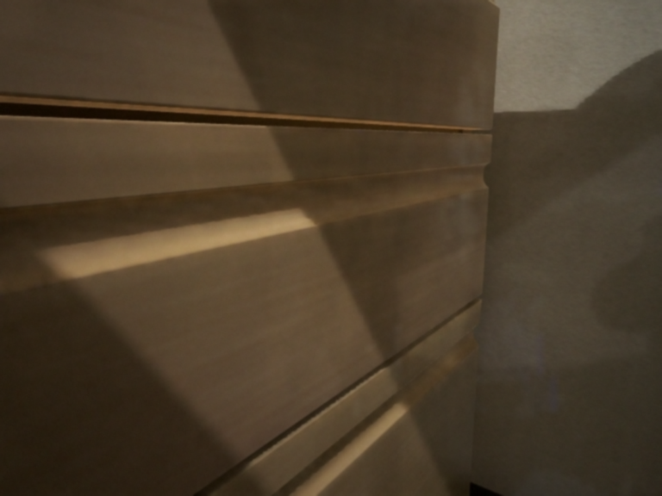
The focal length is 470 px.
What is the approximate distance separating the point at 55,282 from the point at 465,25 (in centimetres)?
30.0

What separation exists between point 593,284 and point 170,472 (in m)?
0.42

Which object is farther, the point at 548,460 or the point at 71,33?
the point at 548,460

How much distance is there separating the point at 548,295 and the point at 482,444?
0.20 meters

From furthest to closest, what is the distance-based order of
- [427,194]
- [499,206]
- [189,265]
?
[499,206] > [427,194] > [189,265]

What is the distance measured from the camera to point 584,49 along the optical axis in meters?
0.42

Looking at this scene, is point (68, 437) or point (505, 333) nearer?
point (68, 437)

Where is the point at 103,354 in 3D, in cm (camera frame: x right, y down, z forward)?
(-6.9, 3.2, 14.2)

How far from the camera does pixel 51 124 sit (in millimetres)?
123

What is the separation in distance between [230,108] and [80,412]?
0.361 feet

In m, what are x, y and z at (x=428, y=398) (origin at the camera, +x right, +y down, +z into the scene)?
(0.073, 0.111, 0.346)

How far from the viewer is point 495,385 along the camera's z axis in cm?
53.0

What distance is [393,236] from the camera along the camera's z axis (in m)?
0.28

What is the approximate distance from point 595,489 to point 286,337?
0.45 m

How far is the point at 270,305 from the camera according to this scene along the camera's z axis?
19.8 centimetres

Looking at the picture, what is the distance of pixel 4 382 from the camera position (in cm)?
12.1

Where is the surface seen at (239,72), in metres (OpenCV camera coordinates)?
(-0.033, -0.063, 0.169)

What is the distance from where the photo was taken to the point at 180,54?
0.15 metres

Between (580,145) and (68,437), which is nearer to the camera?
(68,437)

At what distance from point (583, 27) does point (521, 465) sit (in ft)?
1.50

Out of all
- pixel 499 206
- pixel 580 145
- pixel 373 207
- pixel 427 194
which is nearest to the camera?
pixel 373 207

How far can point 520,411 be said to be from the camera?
20.39 inches

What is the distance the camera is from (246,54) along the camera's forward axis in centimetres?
17.0
